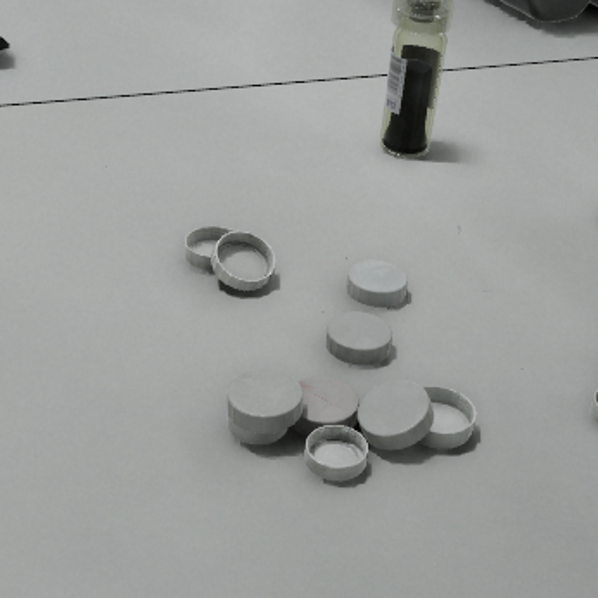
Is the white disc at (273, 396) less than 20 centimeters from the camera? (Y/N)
N.
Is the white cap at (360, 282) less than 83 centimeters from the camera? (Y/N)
Y.
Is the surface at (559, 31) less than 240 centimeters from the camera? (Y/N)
Y.
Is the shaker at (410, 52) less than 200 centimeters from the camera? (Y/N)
Y.
